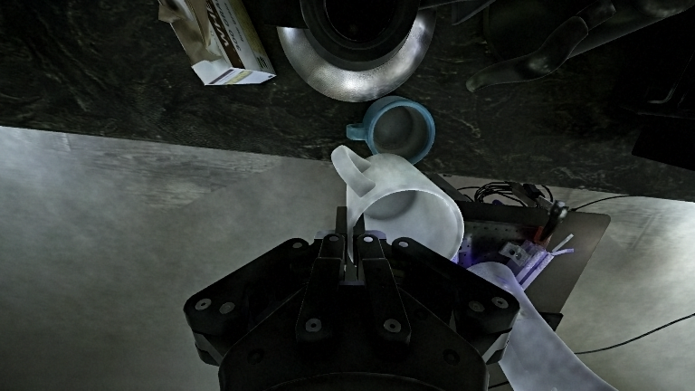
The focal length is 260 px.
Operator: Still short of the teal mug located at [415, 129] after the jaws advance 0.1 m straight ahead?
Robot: yes
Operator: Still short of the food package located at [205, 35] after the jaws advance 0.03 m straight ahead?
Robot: yes
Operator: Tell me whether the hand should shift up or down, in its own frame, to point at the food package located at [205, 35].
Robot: up
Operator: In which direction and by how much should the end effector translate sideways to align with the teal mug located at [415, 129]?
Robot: right by 9.6 cm
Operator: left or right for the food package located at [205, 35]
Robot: left
